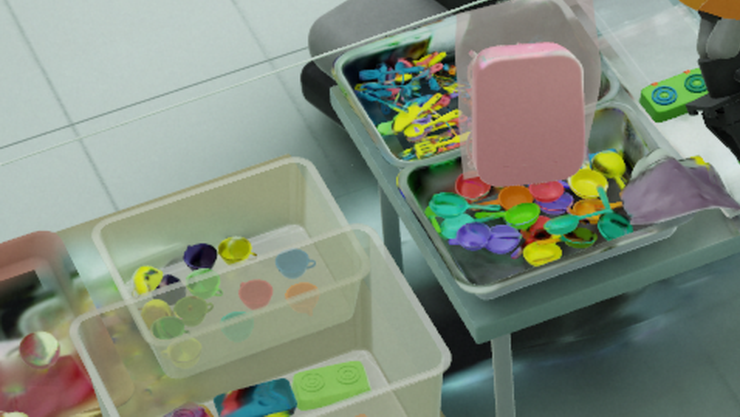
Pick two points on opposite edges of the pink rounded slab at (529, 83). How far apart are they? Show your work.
Real size ≈ 16.2 cm
Edge pixels: (458, 91), (600, 76)
Size in the image = √((600 - 458)² + (91 - 76)²) = 143 px
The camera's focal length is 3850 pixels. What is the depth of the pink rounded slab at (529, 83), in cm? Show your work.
Distance from the camera = focal length × real size / size in the image = 3850 × 16.2 / 143 = 436.2 cm
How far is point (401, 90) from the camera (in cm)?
459.1
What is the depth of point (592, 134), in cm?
453.2
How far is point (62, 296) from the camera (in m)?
4.77
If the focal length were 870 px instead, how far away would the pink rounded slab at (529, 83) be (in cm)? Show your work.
Distance from the camera = focal length × real size / size in the image = 870 × 16.2 / 143 = 98.6 cm
